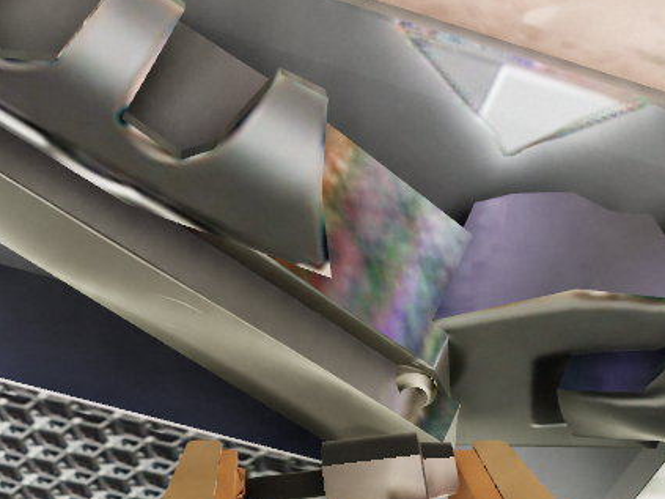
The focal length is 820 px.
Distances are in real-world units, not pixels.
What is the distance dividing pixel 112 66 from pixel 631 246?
9.7 cm

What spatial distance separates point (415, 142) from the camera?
171 mm

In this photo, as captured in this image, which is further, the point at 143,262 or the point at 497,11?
the point at 497,11

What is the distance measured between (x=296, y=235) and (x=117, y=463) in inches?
3.03

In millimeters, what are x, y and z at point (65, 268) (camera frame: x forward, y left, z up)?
(134, 45, -3)

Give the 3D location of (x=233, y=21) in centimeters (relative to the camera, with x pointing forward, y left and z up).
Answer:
(15.7, 1.9, 4.5)

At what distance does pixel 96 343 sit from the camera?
6.90 inches

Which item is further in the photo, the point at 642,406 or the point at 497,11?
the point at 497,11

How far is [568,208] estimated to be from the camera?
15.9 cm

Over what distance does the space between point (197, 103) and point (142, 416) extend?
2.74 inches

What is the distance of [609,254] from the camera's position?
0.15 meters

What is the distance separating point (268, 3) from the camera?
157 millimetres

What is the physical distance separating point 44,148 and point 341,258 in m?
0.05

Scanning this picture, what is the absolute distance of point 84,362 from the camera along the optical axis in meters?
0.17

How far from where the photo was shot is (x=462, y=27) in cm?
17.1

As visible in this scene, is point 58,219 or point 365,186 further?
point 365,186

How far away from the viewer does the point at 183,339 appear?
0.16 meters

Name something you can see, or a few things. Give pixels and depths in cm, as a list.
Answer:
- small metal cylinder [384,482]: 9.7 cm
